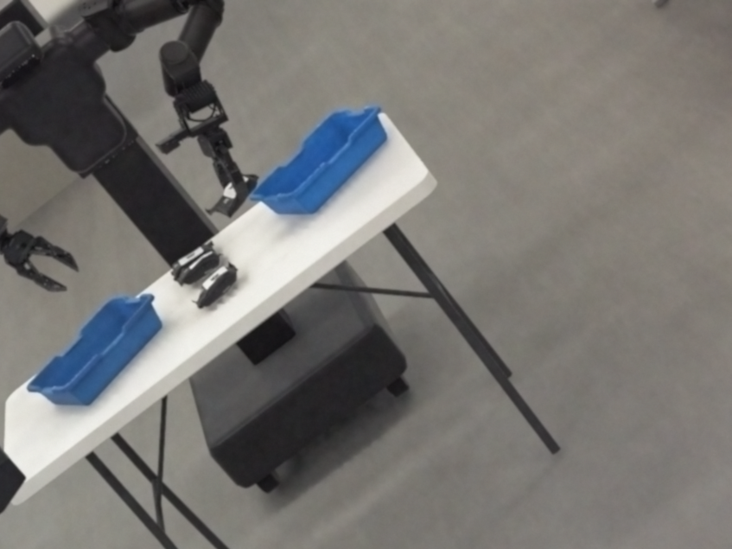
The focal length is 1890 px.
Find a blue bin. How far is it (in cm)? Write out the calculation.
Position in the image: (111, 346)
Opposite edges: (51, 402), (153, 294)
Apparent size = √((153 − 51)² + (402 − 294)²) = 149 px
Physical size ≈ 35.1 cm
Distance from the camera = focal length × physical size / apparent size = 1890 × 35.1 / 149 = 445.2 cm
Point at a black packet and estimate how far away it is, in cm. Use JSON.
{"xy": [229, 209], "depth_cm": 432.8}
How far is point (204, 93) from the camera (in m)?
4.277
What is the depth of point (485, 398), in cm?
482.7
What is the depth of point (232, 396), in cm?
517.7
